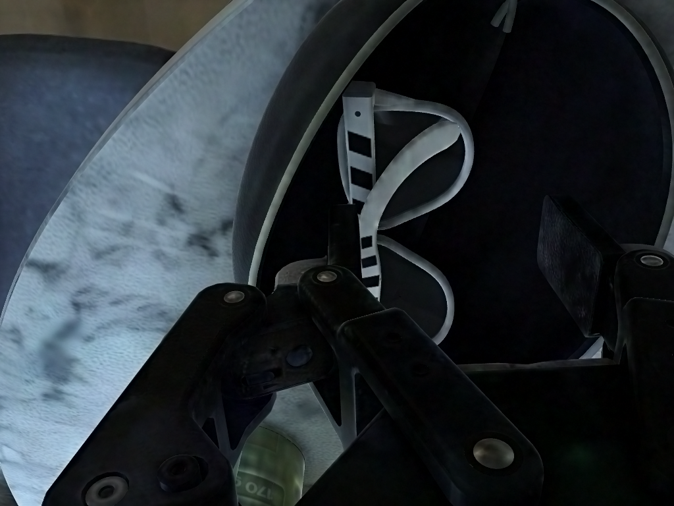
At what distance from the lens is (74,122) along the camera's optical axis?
56.2 centimetres

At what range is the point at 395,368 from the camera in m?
0.09

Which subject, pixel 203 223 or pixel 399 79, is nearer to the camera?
pixel 399 79

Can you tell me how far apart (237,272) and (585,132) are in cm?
11.7

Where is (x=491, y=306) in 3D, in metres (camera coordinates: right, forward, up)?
(0.062, 0.249, -0.022)

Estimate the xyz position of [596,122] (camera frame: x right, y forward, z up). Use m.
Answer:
(0.080, 0.190, 0.040)

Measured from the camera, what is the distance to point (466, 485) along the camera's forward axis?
72mm

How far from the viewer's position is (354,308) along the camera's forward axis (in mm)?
113

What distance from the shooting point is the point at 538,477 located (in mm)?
72

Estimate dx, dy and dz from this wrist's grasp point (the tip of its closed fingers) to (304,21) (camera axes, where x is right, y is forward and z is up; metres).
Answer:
(-0.040, 0.012, 0.062)

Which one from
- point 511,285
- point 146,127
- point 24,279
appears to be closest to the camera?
point 146,127

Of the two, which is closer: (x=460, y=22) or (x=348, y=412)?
(x=348, y=412)

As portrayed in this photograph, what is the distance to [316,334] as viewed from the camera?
0.402ft

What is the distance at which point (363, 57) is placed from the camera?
0.14m

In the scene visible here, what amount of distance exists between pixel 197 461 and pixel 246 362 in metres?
0.04

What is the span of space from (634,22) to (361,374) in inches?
4.25

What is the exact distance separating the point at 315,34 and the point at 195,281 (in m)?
0.14

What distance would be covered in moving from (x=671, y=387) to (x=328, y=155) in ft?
0.46

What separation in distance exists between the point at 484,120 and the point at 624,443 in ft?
0.44

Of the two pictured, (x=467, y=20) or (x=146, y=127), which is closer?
(x=467, y=20)

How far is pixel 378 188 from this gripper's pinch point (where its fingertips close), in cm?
2.7

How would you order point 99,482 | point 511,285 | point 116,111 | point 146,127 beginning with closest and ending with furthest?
1. point 99,482
2. point 146,127
3. point 511,285
4. point 116,111

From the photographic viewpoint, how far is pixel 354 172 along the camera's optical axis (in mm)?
194

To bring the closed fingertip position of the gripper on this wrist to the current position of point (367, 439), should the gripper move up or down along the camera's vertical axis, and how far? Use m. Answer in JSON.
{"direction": "down", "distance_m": 0.034}

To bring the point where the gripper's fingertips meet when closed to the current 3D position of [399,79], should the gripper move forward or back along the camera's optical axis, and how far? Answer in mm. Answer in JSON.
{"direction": "forward", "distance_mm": 19}

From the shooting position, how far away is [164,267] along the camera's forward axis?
0.858 ft

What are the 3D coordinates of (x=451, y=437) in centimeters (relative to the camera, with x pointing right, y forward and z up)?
(1.4, 7.8, -2.3)
